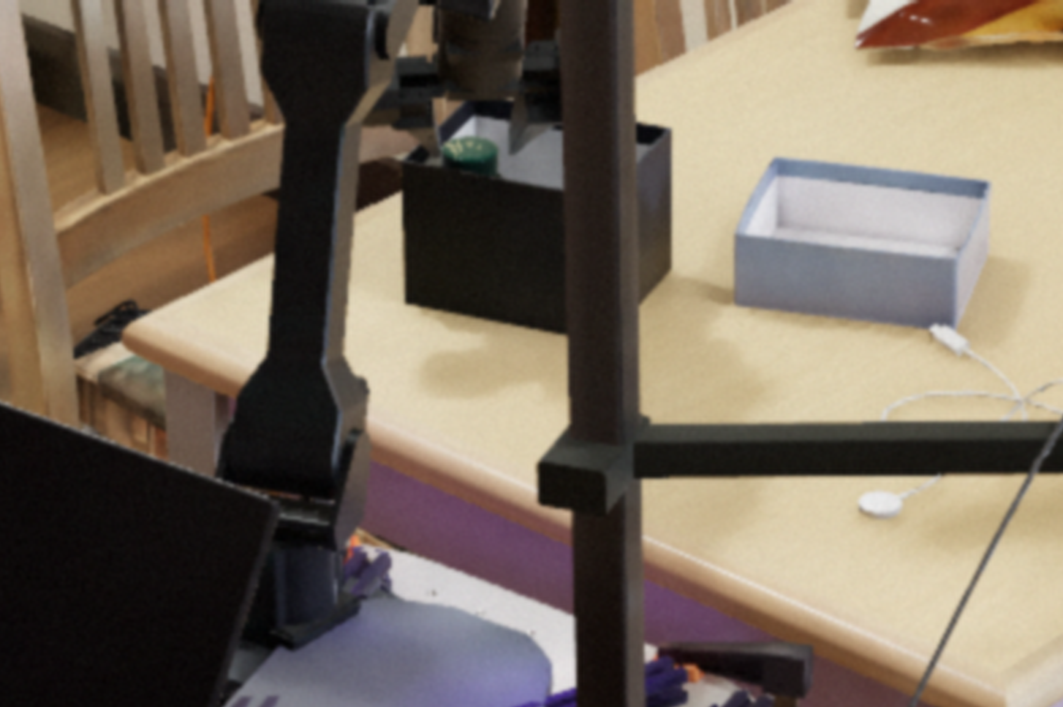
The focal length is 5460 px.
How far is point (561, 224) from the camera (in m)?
3.67
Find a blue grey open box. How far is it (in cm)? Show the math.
Location: (893, 270)
Endpoints: (737, 228), (986, 258)
Apparent size = √((986 − 737)² + (258 − 228)²) = 251 px
Real size ≈ 17.7 cm
Depth = focal length × real size / apparent size = 5460 × 17.7 / 251 = 385.0 cm
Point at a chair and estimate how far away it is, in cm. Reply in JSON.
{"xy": [12, 150], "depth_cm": 424.7}
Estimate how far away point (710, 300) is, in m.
3.76
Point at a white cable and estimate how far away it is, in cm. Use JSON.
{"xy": [950, 341], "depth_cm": 369.0}
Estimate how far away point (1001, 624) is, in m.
3.38
